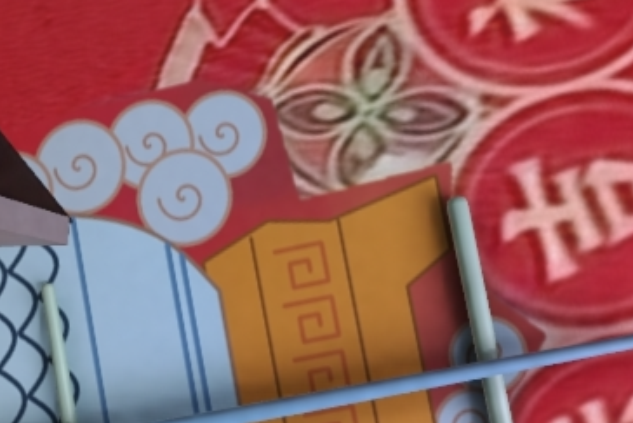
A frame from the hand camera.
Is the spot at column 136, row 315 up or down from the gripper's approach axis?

up

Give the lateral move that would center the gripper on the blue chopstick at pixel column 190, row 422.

1.9cm to the right

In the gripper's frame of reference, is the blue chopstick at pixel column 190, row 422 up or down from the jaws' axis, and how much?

2.2cm down

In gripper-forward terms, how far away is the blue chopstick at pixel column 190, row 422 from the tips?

5.9cm

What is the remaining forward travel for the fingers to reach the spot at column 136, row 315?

7.0cm

